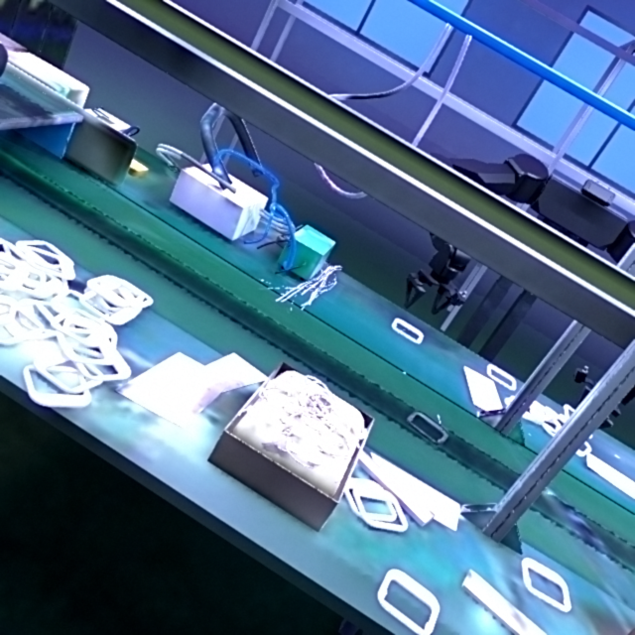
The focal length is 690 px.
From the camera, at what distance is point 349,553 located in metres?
1.01

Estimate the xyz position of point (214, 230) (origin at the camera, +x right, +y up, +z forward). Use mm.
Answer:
(-268, 227, 1805)

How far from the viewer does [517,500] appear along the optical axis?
46.72 inches

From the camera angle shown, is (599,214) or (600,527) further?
(599,214)

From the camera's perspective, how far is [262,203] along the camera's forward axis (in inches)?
73.60

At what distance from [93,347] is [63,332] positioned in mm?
56

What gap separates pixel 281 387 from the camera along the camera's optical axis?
1.15 m

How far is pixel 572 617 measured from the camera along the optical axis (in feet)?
3.75

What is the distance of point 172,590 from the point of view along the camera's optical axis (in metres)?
1.77

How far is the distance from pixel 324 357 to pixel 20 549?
88.2 centimetres

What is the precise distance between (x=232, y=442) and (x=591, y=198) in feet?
4.85

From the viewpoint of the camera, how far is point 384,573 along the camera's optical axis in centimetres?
101.0

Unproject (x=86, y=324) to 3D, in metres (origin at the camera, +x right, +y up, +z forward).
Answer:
(-0.384, -0.012, 1.151)

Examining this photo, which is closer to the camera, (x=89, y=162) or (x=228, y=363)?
(x=228, y=363)

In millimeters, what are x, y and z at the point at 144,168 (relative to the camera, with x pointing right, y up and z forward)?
(-472, 407, 1884)

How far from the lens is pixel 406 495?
1.18m

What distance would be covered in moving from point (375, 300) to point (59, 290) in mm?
967

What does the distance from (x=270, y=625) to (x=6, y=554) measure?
691 millimetres

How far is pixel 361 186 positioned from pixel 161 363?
0.45 meters

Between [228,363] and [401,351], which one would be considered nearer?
[228,363]

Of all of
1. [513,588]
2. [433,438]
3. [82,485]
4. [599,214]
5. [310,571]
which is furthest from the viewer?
[599,214]

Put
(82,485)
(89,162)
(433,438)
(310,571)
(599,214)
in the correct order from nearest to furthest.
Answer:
(310,571), (433,438), (89,162), (82,485), (599,214)

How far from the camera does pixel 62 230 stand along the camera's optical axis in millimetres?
1415
